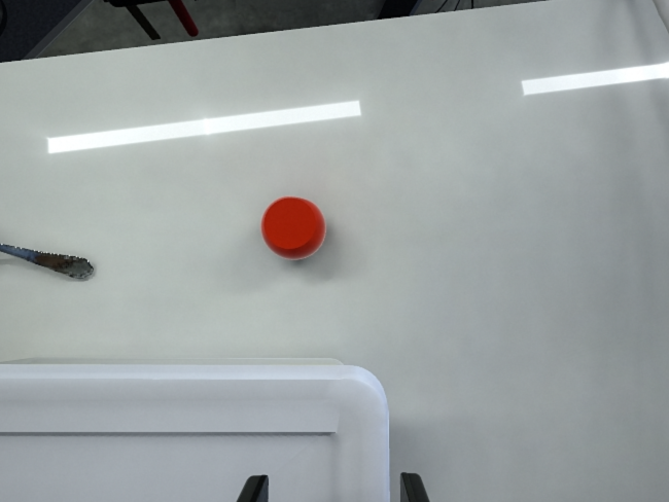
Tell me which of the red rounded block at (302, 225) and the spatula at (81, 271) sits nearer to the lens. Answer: The red rounded block.
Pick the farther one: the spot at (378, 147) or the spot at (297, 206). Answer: The spot at (378, 147) is more distant.
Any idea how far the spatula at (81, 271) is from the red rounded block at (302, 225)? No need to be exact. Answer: ~21 cm
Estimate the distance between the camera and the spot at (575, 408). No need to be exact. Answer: Roughly 26 cm.
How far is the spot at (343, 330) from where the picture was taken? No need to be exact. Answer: Somewhere near 27 cm.
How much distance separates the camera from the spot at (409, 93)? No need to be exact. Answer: Roughly 29 cm from the viewpoint.
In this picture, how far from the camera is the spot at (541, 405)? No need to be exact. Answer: It's roughly 26 cm from the lens.
